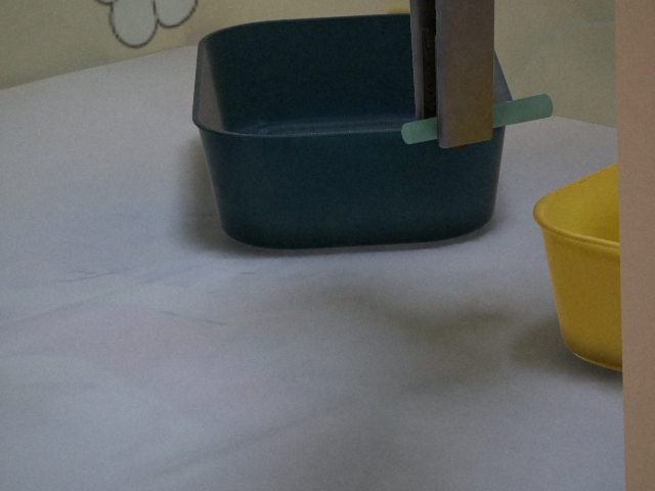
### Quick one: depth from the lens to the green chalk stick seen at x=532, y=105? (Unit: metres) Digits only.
1.14

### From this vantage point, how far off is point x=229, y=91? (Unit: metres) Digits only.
1.46

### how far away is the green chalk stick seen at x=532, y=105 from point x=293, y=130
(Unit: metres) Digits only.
0.36

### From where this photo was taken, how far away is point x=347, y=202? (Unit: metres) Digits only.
1.27

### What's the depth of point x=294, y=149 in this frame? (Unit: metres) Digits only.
1.25

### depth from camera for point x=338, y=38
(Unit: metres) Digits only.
1.48

